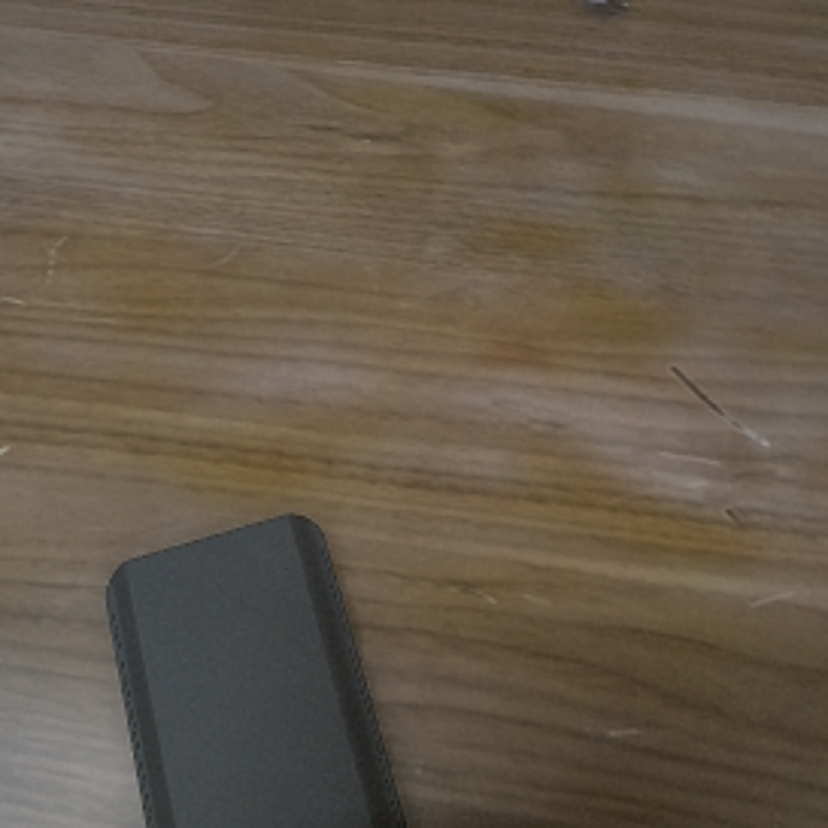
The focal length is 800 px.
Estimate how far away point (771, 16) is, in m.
0.32
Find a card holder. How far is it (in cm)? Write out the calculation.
Pixel: (277, 671)
Opposite edges: (128, 717), (363, 674)
Apparent size = √((363 - 128)² + (717 - 674)²) = 239 px
Physical size ≈ 6.4 cm
Depth = focal length × physical size / apparent size = 800 × 6.4 / 239 = 21.4 cm
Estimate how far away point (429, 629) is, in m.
0.23
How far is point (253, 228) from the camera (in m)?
0.28
